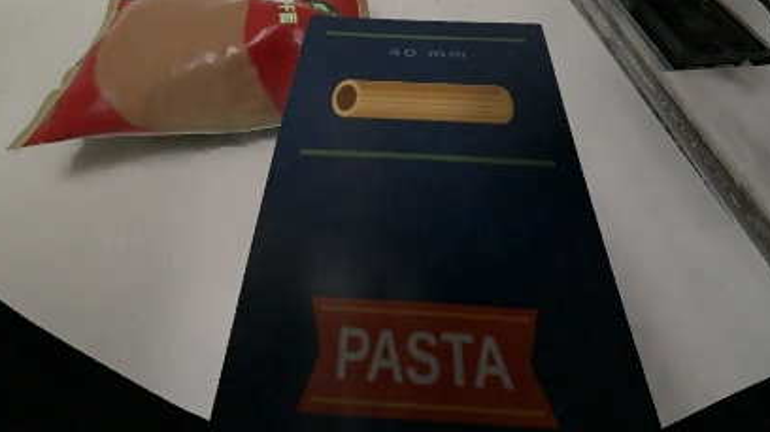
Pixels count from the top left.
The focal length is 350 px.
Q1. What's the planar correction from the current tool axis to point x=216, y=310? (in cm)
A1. left: 10.9 cm and down: 1.5 cm

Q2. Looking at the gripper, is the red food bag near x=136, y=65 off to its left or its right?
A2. left

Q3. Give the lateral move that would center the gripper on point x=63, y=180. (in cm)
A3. left: 23.6 cm

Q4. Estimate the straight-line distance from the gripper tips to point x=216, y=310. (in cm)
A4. around 16.3 cm

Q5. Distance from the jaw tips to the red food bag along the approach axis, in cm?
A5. around 13.8 cm

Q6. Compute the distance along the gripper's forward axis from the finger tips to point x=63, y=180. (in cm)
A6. around 15.9 cm

